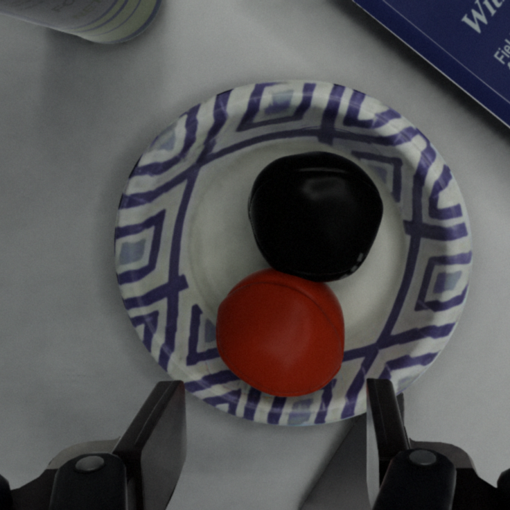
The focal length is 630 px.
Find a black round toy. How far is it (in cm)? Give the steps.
Pixel: (316, 220)
Edge pixels: (249, 193), (376, 235)
Size in pixels = sqrt((376 - 249)**2 + (235 - 193)**2) = 134 px
Real size ~ 5.4 cm
Depth = focal length * real size / size in pixels = 630 * 5.4 / 134 = 25.4 cm
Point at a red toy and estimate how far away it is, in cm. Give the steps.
Pixel: (267, 326)
Edge pixels: (217, 315), (343, 351)
Size in pixels = sqrt((343 - 217)**2 + (351 - 315)**2) = 131 px
Real size ~ 5.5 cm
Depth = focal length * real size / size in pixels = 630 * 5.5 / 131 = 26.5 cm
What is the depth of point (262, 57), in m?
0.282
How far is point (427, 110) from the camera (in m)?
0.287
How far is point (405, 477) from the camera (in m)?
0.107
